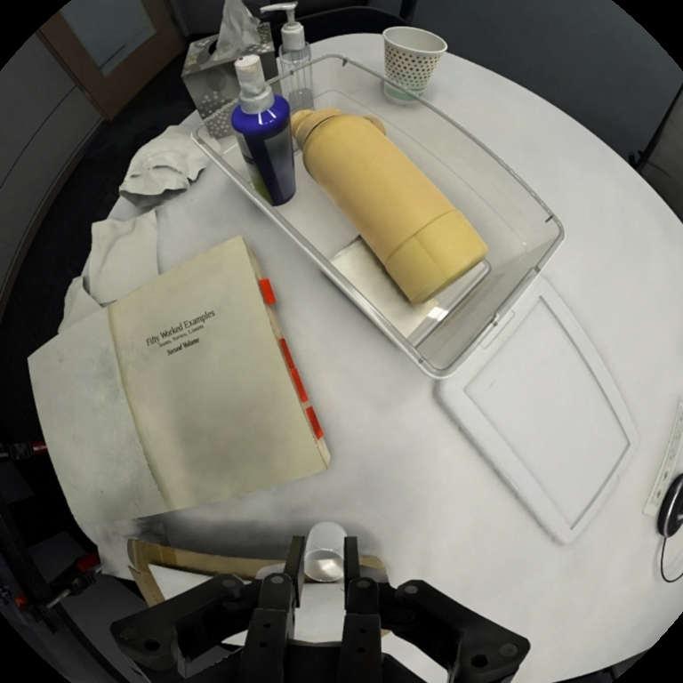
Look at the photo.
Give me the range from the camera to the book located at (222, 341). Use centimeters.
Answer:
26.8 cm
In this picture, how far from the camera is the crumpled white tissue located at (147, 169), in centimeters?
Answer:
28.2 cm
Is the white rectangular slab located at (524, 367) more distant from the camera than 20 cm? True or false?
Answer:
true
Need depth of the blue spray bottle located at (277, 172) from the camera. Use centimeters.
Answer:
25.7 cm
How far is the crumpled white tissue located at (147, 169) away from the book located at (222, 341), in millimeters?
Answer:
258 mm
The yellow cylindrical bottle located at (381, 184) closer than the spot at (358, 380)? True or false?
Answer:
true
